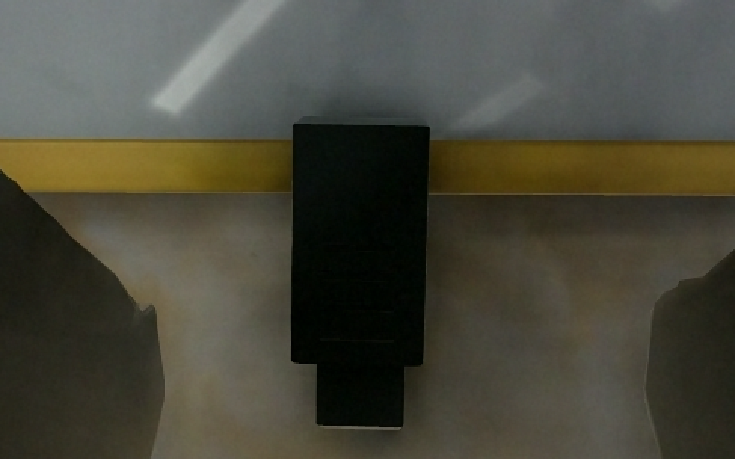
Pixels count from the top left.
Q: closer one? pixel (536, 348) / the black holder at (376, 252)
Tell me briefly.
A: The black holder at (376, 252) sits closer.
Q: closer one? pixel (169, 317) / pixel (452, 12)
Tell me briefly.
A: Pixel (452, 12) sits closer.
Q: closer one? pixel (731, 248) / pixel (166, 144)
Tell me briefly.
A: Pixel (166, 144) sits closer.
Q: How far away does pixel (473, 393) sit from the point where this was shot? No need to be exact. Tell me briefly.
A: It's 11 cm away.
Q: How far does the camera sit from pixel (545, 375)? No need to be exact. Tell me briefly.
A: I'd say 11 cm.
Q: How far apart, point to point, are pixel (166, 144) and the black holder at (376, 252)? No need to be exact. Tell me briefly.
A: It's about 3 cm.
